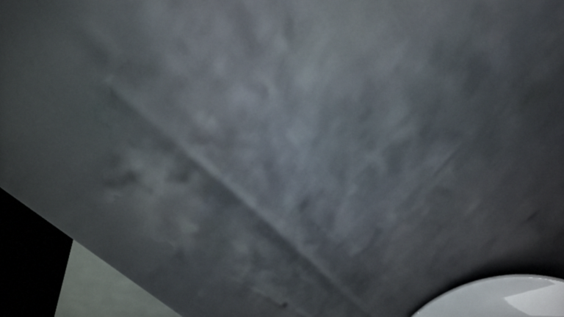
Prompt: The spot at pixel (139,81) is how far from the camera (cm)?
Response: 21.1 cm

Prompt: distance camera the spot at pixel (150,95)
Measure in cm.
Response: 21.5 cm

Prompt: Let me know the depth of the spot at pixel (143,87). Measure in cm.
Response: 21.2 cm

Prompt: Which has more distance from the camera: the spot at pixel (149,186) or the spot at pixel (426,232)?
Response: the spot at pixel (426,232)

